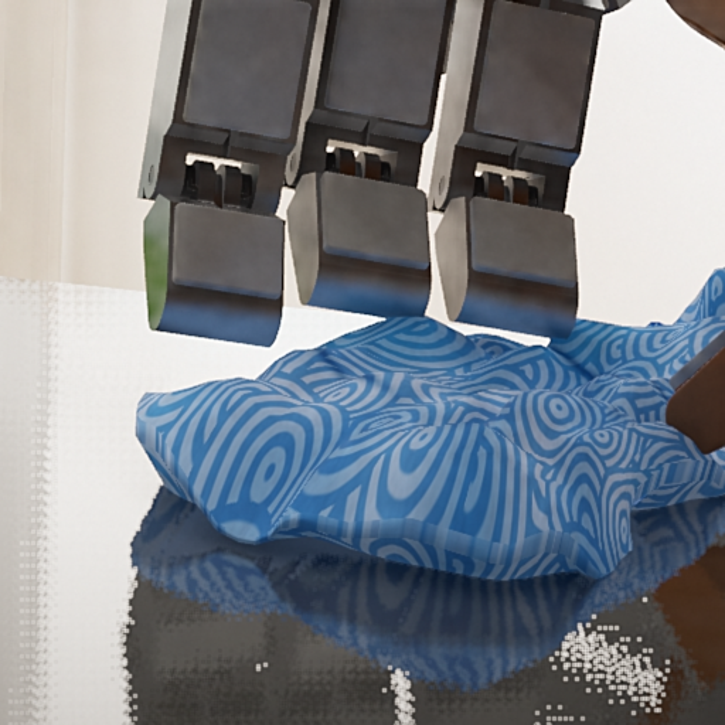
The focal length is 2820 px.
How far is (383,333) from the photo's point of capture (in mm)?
665

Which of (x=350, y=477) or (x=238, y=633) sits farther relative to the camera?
(x=350, y=477)

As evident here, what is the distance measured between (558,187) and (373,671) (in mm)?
223

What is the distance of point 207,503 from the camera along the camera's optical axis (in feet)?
1.931

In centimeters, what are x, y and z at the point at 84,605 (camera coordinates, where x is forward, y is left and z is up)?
(53.7, 5.3, -4.6)

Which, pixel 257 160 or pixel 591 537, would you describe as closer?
pixel 591 537

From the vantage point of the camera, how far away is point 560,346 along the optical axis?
67.9 cm

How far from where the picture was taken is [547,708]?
49.2 cm

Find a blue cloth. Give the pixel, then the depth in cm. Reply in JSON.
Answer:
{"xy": [560, 449], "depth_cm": 59.3}

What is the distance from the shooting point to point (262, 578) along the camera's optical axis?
56.1cm

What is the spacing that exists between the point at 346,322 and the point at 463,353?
15.8cm

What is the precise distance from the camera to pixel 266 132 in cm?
66.6

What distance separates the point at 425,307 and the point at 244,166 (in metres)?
0.058

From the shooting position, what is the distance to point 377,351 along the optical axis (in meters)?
0.655

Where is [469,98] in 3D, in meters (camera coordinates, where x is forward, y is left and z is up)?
(0.689, -0.026, 0.064)

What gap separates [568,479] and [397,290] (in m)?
0.098

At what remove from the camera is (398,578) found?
566 mm

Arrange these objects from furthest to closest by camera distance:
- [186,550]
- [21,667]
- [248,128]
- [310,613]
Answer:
[248,128] > [186,550] > [310,613] > [21,667]
